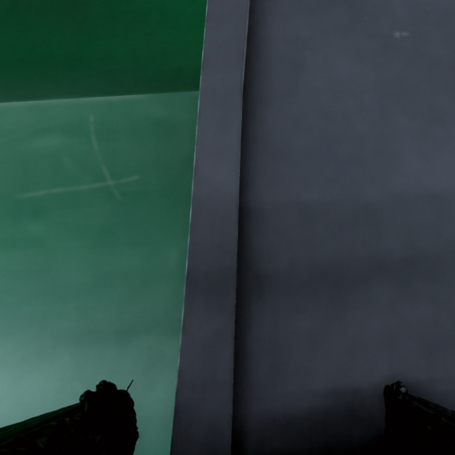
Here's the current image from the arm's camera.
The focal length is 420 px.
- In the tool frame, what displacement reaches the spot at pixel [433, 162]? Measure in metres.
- Move the gripper 0.048 metres right, 0.054 metres up and 0.036 metres forward.
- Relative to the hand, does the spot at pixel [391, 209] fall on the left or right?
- Right.
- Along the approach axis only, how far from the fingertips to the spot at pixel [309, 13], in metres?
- Still 0.061 metres.
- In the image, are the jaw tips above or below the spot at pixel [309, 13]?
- The jaw tips appear below the spot at pixel [309, 13] in the image.
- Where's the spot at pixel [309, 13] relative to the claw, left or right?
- Easy: right.
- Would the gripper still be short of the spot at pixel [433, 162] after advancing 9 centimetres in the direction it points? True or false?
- False.
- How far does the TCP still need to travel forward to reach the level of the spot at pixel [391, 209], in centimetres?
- Still 2.9 centimetres.
